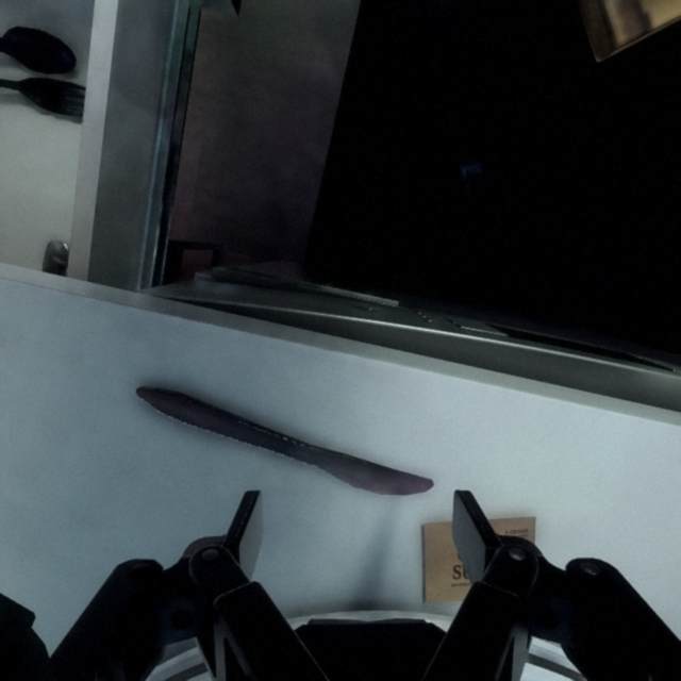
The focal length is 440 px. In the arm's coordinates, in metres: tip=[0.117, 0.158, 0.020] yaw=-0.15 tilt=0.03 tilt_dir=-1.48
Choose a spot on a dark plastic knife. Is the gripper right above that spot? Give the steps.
Dark plastic knife: pixel (372, 471)
Spot straight below the gripper: (352, 449)
Gap right in the picture: about 0.011 m
Gap up in the picture: about -0.011 m
Picture right, in the arm's axes = (cos(yaw), sin(yaw)) = (cos(-0.15), sin(-0.15)) = (0.989, -0.149)
Picture up, in the arm's axes = (-sin(yaw), cos(yaw)) = (0.149, 0.989)
Move = gap right * picture right + gap up * picture up = 0.011 * (0.989, -0.149) + (-0.011) * (0.149, 0.989) = (0.009, -0.013) m
Target = tip + move = (0.117, 0.158) + (0.009, -0.013) = (0.126, 0.145) m
Distance to move = sqrt(0.009^2 + (-0.013)^2) = 0.016 m
Lined up (within 0.02 m)? 0.016 < 0.02, so yes
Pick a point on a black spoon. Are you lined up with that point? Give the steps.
Black spoon: pixel (42, 49)
Spot straight below the gripper: (352, 449)
Gap right in the picture: about -0.228 m
Gap up in the picture: about 0.251 m
Picture right, in the arm's axes = (cos(yaw), sin(yaw)) = (cos(-0.15), sin(-0.15)) = (0.989, -0.149)
Picture up, in the arm's axes = (-sin(yaw), cos(yaw)) = (0.149, 0.989)
Move = gap right * picture right + gap up * picture up = -0.228 * (0.989, -0.149) + 0.251 * (0.149, 0.989) = (-0.188, 0.282) m
Target = tip + move = (0.117, 0.158) + (-0.188, 0.282) = (-0.071, 0.440) m
Distance to move = sqrt((-0.188)^2 + 0.282^2) = 0.339 m
Lined up (within 0.02 m)? 0.339 >= 0.02, so no
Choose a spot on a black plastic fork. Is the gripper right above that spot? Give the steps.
Black plastic fork: pixel (53, 89)
Spot straight below the gripper: (352, 449)
Gap right in the picture: about -0.224 m
Gap up in the picture: about 0.223 m
Picture right, in the arm's axes = (cos(yaw), sin(yaw)) = (cos(-0.15), sin(-0.15)) = (0.989, -0.149)
Picture up, in the arm's axes = (-sin(yaw), cos(yaw)) = (0.149, 0.989)
Move = gap right * picture right + gap up * picture up = -0.224 * (0.989, -0.149) + 0.223 * (0.149, 0.989) = (-0.188, 0.254) m
Target = tip + move = (0.117, 0.158) + (-0.188, 0.254) = (-0.071, 0.412) m
Distance to move = sqrt((-0.188)^2 + 0.254^2) = 0.316 m
Lined up (within 0.02 m)? 0.316 >= 0.02, so no
